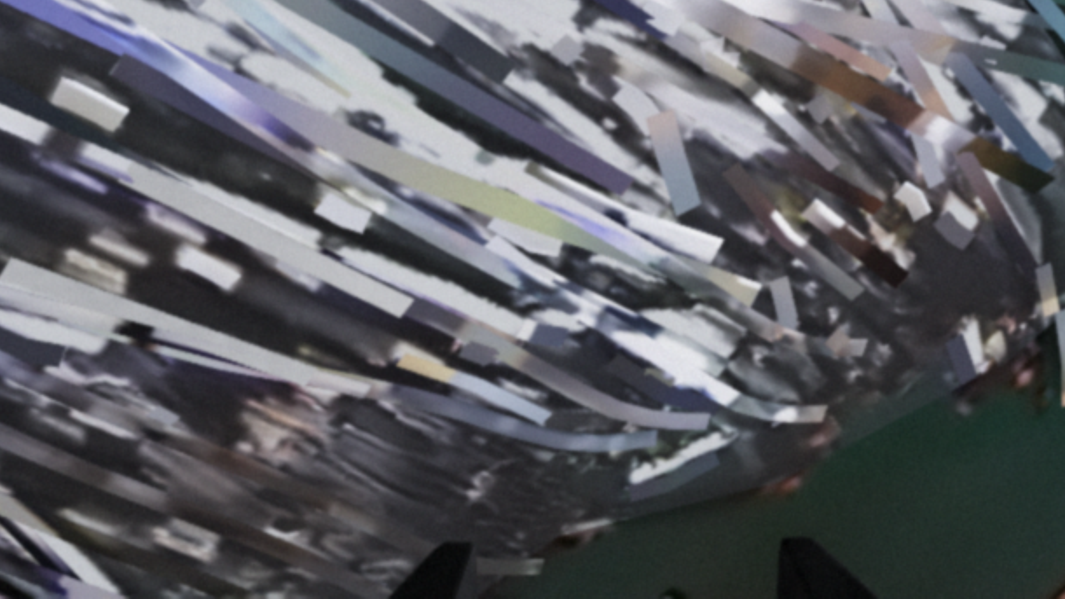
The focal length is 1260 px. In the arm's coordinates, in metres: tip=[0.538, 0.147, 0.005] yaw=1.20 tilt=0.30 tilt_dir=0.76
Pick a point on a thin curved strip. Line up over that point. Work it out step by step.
Thin curved strip: at (510, 425)
Going straight down, the gripper lands at: (476, 196)
Gap right in the image ≈ 0.003 m
Gap up in the image ≈ -0.042 m
Image right, in the arm's axes = (cos(yaw), sin(yaw)) = (cos(1.20), sin(1.20)) = (0.362, 0.932)
Image up, in the arm's axes = (-sin(yaw), cos(yaw)) = (-0.932, 0.362)
Move = gap right × image right + gap up × image up = 0.003 × (0.362, 0.932) + (-0.042) × (-0.932, 0.362) = (0.040, -0.012) m
Target = tip + move = (0.538, 0.147) + (0.040, -0.012) = (0.578, 0.135) m
Length of the move = √(0.040² + (-0.012)²) = 0.042 m
Lined up before the move (within 0.02 m)? 0.042 ≥ 0.02, so no
